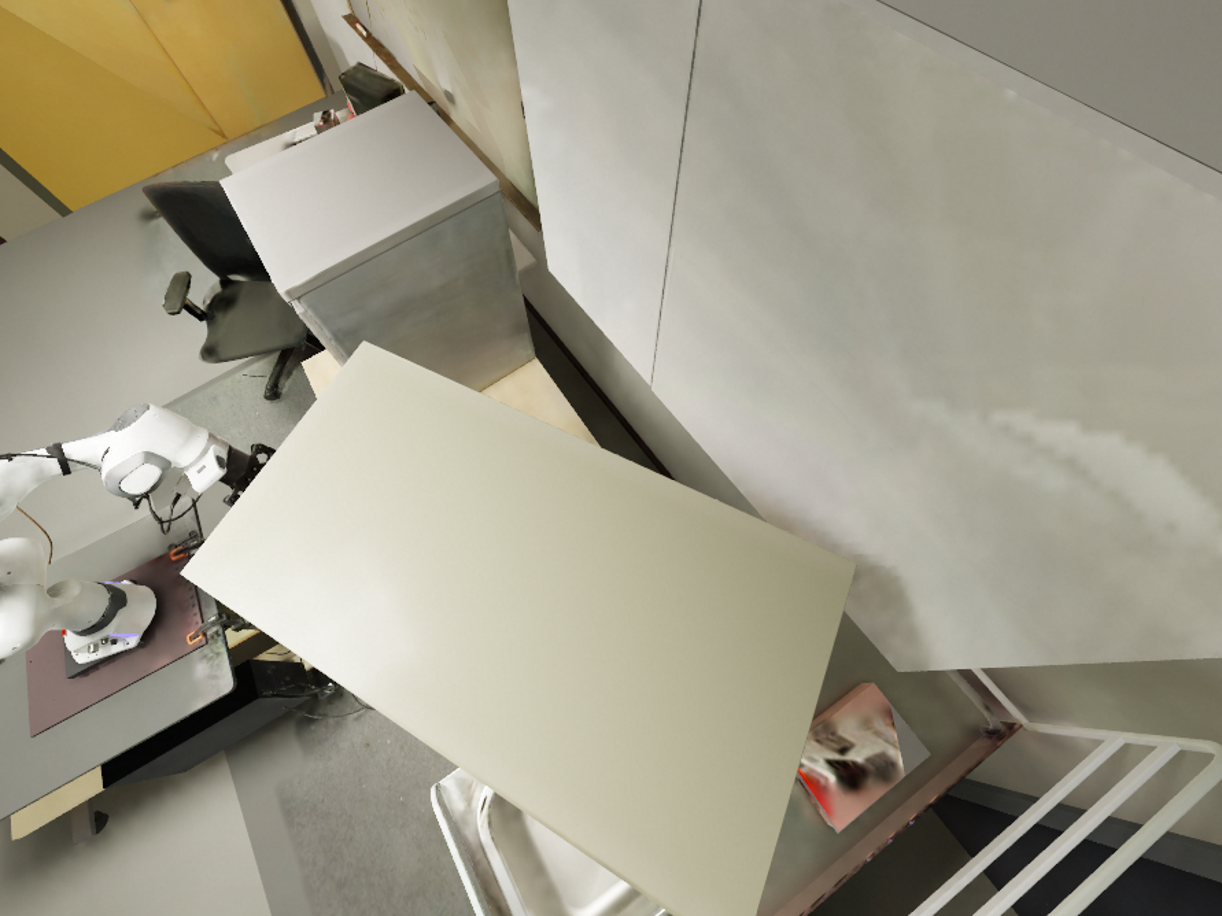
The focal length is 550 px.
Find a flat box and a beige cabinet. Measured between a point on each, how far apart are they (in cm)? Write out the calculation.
Flat box: pixel (857, 735), depth ~ 112.9 cm
Beige cabinet: pixel (591, 691), depth ~ 58.0 cm
Gap in the image plane ~ 70.2 cm
Depth gap = 112.9 - 58.0 = 54.9 cm
Distance = sqrt(gap in the image plane**2 + depth gap**2) = sqrt(70.2**2 + 54.9**2) = 89.1 cm
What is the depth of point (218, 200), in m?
2.082
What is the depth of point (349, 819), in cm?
192.5
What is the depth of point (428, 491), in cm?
70.0
